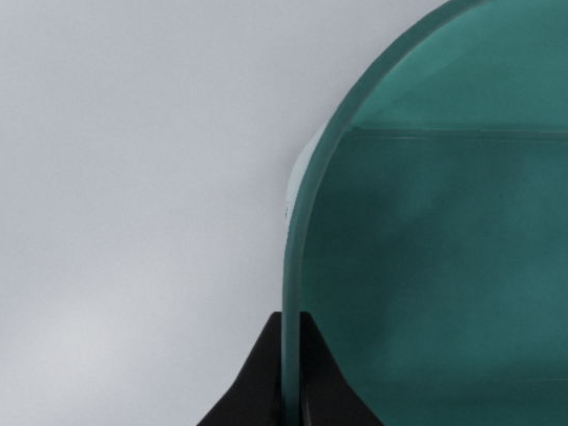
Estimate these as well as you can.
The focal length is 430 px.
Give me the direct distance from the surface at (x=355, y=32) to the surface at (x=270, y=147). (Unit: millimeters)
Measured point to point, the surface at (x=355, y=32) and the surface at (x=270, y=147) are 73mm apart.
How far is the surface at (x=79, y=23) to the surface at (x=56, y=178)? (Unit: millimeters)
Between the surface at (x=79, y=23) and the surface at (x=56, y=178), the distance is 75mm.
Distance of the surface at (x=564, y=164) from the lens? (Unit: millimeters)
The camera sees the surface at (x=564, y=164) at a depth of 223mm.
How far off is the surface at (x=79, y=119) from the surface at (x=564, y=164)? (Unit: millimeters)
Straight-line distance, the surface at (x=564, y=164) to the surface at (x=79, y=119): 250mm.
